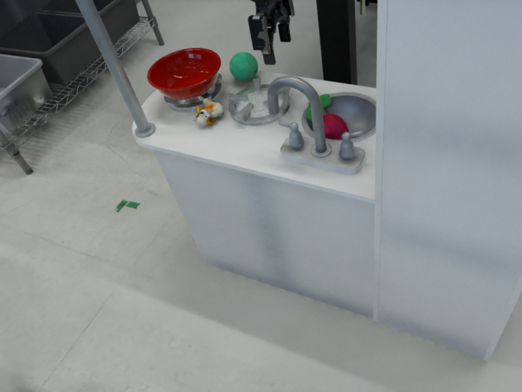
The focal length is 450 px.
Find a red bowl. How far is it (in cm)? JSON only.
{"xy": [175, 68], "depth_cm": 101.6}
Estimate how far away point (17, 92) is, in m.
1.531
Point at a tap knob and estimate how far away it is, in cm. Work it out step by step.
Pixel: (298, 140)
Edges: (287, 123), (300, 149)
Apparent span = √((300 - 287)² + (149 - 123)²) = 29 px
Physical span ≈ 5.3 cm
Depth = focal length × physical span / apparent span = 450 × 5.3 / 29 = 82.2 cm
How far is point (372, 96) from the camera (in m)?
0.939
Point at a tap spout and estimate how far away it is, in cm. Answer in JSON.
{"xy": [300, 84], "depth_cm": 72.1}
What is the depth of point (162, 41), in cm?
211.1
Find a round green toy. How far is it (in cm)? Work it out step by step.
Pixel: (244, 65)
Edges: (233, 56), (253, 76)
Apparent span = √((253 - 233)² + (76 - 56)²) = 28 px
Physical span ≈ 6.3 cm
Depth = focal length × physical span / apparent span = 450 × 6.3 / 28 = 101.2 cm
